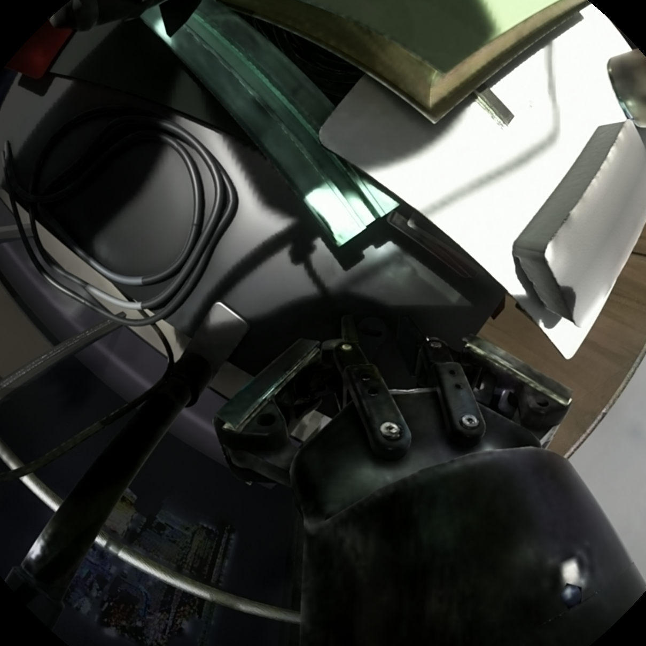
Prompt: Can you see whether the cable coil at [152, 119] or the grey rectangular block at [590, 240] is farther from the camera?
Response: The cable coil.

Prompt: Find the depth of the point at [508, 251]. I need it in centimeters. No need to be exact. Say it as you would aloud.
Response: Twelve centimetres.

Prompt: How far is the point at [150, 300] from me, looking through this camera, in centimeters? No need to be exact. Say it as you would aloud.
Response: Seventeen centimetres.

Prompt: How far apart, point to point, are the point at [196, 146] and the cable coil at [152, 119], in centimeters? No need to be exact. Say it as you would aloud.
Response: Four centimetres.

Prompt: Which object, the point at [251, 324] or the point at [196, 146], has more distance to the camera?
Response: The point at [251, 324].

Prompt: Which is at a greater distance from the camera, the point at [241, 53] or the point at [107, 165]?
Response: The point at [107, 165].

Prompt: What depth would a depth sensor at the camera report for the point at [387, 265], in centimeters? No need to be exact. Say it as you would aloud.
Response: Seventeen centimetres.

Prompt: Estimate how far the point at [150, 300] lies from the grey rectangular block at [590, 240] in the physical scene. I need it in centimeters. No need to be exact. Say it as you would aloud.
Response: Twenty-five centimetres.

